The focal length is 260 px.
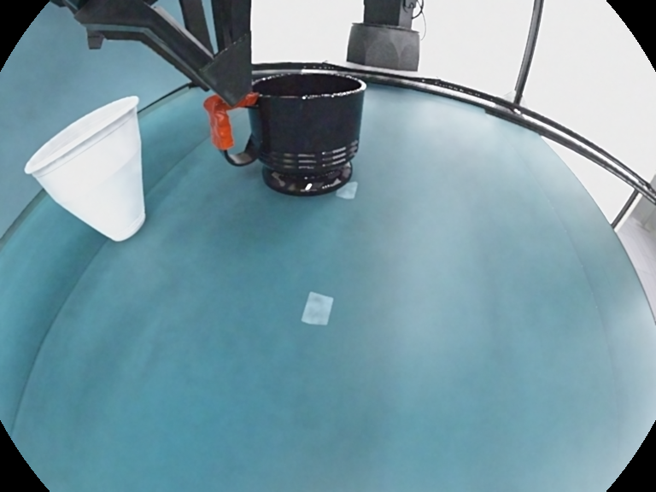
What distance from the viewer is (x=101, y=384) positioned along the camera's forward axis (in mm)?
73

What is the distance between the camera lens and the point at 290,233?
0.139m

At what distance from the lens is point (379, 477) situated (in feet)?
0.205

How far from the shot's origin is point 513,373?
8.5 centimetres

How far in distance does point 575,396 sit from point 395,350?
108 mm

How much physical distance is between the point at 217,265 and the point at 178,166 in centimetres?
12.6

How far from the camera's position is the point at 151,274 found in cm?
11.7

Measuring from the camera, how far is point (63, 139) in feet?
0.306

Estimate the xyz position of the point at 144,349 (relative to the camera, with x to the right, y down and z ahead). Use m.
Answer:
(-0.084, 0.048, 0.090)

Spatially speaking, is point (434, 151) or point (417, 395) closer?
point (417, 395)

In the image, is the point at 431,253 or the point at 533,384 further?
the point at 431,253

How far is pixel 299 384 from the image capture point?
0.286 ft

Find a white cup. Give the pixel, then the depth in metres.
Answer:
(81,167), 0.077 metres

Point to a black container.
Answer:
(304,149)

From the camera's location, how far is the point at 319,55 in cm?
63.0

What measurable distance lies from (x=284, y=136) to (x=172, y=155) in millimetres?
157

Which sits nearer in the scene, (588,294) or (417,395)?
(417,395)

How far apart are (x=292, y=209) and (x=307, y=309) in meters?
0.067

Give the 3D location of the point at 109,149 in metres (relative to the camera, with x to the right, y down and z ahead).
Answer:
(-0.107, -0.048, 0.087)
